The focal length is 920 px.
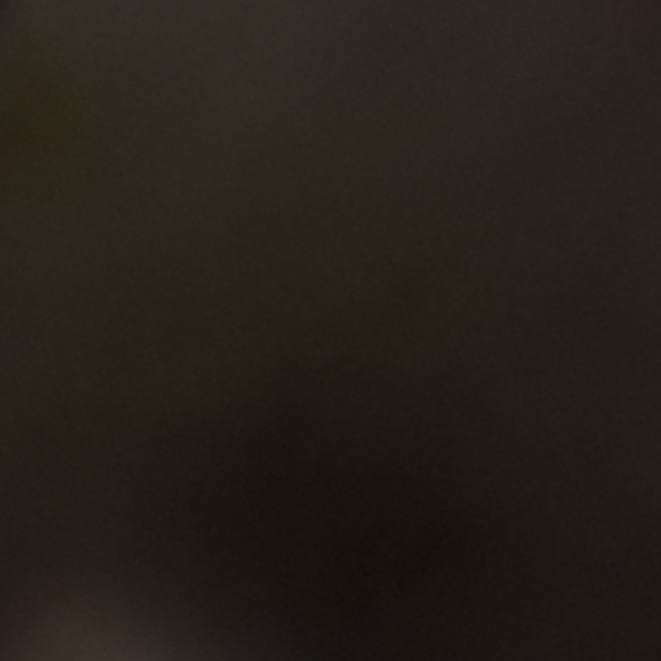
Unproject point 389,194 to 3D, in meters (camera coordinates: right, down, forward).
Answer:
(0.015, -0.034, 0.227)

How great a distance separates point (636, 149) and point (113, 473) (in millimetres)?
151

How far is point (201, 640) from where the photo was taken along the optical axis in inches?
8.57

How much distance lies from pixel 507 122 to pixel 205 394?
10.1 cm

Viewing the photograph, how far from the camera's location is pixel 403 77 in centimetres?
22.9

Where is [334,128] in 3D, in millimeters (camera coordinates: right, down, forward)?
(1, -51, 229)

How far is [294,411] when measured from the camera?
22.2 cm

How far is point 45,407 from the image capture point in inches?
8.81

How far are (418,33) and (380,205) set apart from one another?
0.150 feet

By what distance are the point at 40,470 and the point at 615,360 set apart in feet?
0.462

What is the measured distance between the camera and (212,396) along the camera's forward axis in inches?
8.78

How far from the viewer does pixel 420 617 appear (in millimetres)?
217

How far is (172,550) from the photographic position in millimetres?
220

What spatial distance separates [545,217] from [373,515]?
84 mm

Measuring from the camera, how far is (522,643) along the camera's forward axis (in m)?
0.216

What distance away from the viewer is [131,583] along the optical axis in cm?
21.9

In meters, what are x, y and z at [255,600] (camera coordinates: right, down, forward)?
(-0.017, 0.063, 0.218)
